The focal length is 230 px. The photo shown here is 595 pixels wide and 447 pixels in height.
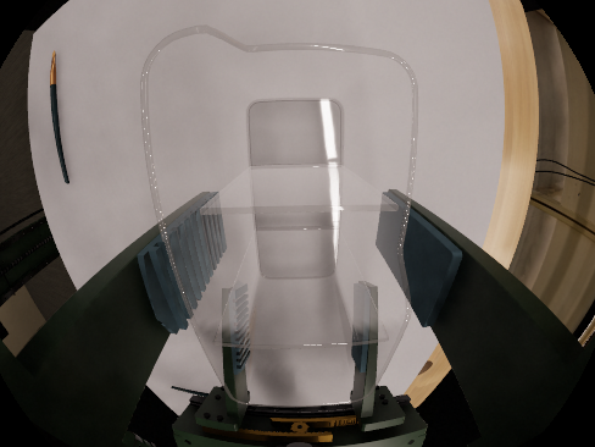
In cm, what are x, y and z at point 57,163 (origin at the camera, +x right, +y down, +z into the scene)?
(-25.1, -6.3, 13.5)

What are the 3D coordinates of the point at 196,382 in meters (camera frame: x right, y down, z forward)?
(-0.156, 0.252, 0.270)

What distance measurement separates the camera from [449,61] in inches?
4.22

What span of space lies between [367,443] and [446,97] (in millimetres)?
225

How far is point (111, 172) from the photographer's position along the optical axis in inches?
5.60

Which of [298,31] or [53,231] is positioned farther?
[53,231]

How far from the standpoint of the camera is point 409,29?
101mm

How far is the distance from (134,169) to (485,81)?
28.7cm

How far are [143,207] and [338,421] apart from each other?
0.209 m

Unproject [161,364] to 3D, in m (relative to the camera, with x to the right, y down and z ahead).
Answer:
(-0.207, 0.218, 0.256)

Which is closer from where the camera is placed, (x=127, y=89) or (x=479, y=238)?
(x=127, y=89)

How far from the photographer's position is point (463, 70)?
0.108m

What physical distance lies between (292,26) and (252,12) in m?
0.029

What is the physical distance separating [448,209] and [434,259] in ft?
0.458

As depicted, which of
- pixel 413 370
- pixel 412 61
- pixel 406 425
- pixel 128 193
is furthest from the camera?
pixel 413 370

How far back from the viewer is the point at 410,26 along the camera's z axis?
0.099m

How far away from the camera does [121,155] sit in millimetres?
137

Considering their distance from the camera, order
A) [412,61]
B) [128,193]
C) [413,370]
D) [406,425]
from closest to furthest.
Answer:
[406,425]
[412,61]
[128,193]
[413,370]

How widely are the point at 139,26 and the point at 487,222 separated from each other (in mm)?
336

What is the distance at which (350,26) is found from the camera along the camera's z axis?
0.340 ft

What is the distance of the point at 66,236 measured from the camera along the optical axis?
0.169m

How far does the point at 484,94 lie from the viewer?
0.371ft
